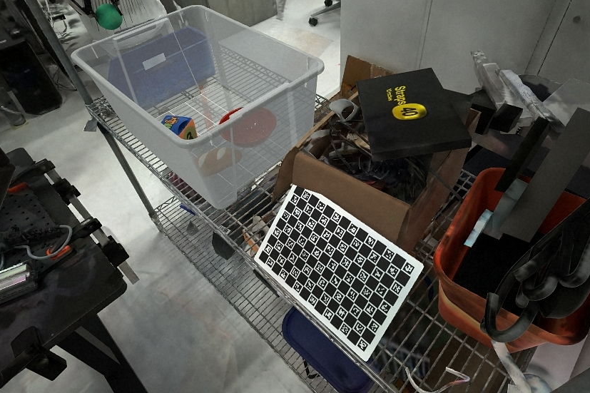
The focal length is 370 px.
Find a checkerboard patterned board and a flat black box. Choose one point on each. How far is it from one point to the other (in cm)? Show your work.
Checkerboard patterned board: at (355, 269), depth ~ 67.4 cm
Flat black box: at (421, 122), depth ~ 67.8 cm
Difference in the image plane ~ 29.4 cm
Depth difference = 67.8 - 67.4 = 0.4 cm
Straight-line distance = sqrt(difference in the image plane**2 + depth difference**2) = sqrt(29.4**2 + 0.4**2) = 29.4 cm
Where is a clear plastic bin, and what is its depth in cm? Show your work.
Pixel: (275, 74)
Edge pixels: (142, 143), (252, 27)
Size in pixels = sqrt((252 - 142)**2 + (143 - 27)**2) = 160 px
True size ~ 42.1 cm
Distance = focal length * true size / size in pixels = 370 * 42.1 / 160 = 97.4 cm
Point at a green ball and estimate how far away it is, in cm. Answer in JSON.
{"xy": [110, 18], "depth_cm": 100.4}
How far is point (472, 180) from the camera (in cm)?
124.2
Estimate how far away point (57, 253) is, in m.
0.715
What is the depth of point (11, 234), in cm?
74.6
